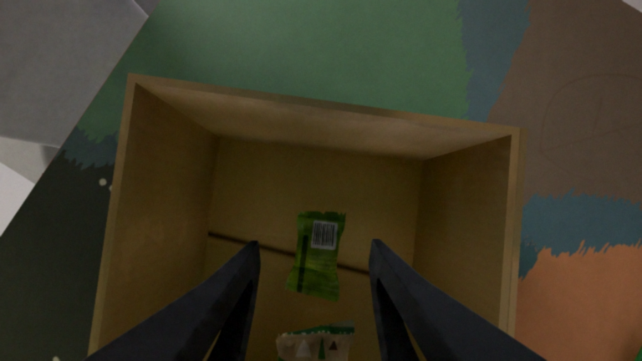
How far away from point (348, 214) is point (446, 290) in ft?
0.249

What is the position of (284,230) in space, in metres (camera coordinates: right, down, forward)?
(-0.025, 0.034, 0.193)

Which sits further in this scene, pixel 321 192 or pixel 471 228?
pixel 321 192

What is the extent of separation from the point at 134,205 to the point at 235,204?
0.089 metres

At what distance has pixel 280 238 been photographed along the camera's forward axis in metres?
0.192

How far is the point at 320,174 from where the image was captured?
0.195 meters

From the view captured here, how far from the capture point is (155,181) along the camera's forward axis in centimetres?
11.8

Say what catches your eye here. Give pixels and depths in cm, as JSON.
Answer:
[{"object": "green candy packet", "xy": [311, 272], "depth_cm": 18.4}]

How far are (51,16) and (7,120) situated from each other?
0.091m

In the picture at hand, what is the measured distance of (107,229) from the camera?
0.314 feet

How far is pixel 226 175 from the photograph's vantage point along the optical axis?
0.194 metres

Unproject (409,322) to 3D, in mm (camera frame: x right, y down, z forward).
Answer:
(22, 35, 70)

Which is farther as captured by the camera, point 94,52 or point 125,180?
point 94,52

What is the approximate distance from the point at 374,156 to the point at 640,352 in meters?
0.217

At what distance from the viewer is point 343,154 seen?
19.6 centimetres

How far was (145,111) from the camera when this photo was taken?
0.345 ft

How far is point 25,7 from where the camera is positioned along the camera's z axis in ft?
0.646

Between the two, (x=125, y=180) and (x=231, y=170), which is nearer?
(x=125, y=180)
